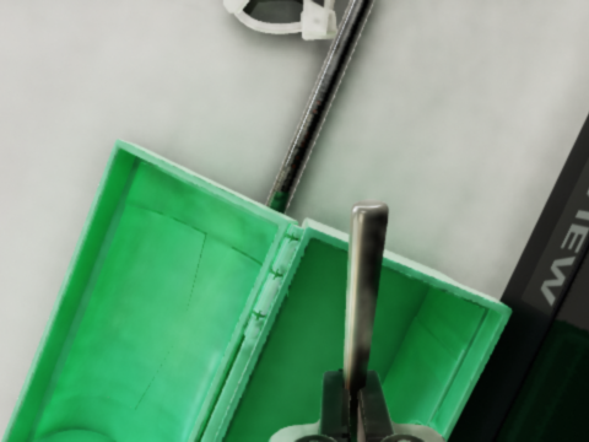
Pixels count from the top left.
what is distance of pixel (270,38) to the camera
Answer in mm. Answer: I'd estimate 181 mm.
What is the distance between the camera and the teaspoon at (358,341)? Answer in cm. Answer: The camera is 10.2 cm from the teaspoon at (358,341).
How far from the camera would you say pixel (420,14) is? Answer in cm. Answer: Looks like 18.0 cm.
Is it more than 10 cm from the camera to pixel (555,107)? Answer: Yes.
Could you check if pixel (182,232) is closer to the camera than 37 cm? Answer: Yes.
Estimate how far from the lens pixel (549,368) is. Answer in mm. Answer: The depth is 125 mm.
